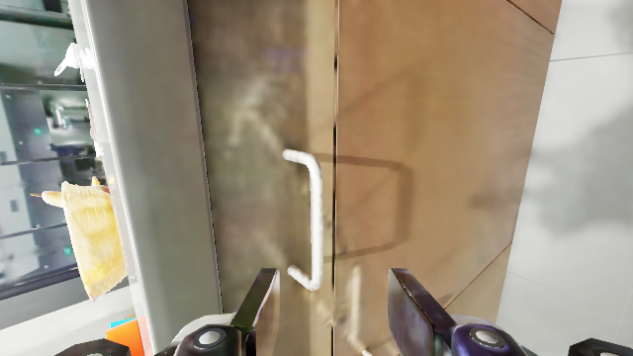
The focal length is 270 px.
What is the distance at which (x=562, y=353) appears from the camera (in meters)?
0.76

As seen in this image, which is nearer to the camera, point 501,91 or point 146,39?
point 146,39

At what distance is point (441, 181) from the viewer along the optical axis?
0.38m

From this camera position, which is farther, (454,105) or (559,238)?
(559,238)

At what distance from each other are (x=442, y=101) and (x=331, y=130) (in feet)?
0.62

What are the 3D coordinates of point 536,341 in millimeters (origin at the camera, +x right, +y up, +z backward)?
(662, -492, -799)

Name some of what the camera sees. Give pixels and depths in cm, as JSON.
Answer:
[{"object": "white clip", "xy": [70, 56], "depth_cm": 54.7}]

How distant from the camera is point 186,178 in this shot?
137mm

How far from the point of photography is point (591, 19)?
0.61 metres

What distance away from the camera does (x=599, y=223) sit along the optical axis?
0.65 metres

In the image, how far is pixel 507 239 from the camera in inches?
27.16

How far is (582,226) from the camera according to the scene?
0.68 meters

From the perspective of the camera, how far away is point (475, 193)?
470mm

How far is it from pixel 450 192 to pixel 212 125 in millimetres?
363

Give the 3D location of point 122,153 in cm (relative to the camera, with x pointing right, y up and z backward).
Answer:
(-8.6, 1.1, -11.8)

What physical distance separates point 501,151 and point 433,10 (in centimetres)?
35.9

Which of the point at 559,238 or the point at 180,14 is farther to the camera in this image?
the point at 559,238

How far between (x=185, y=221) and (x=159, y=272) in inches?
1.14
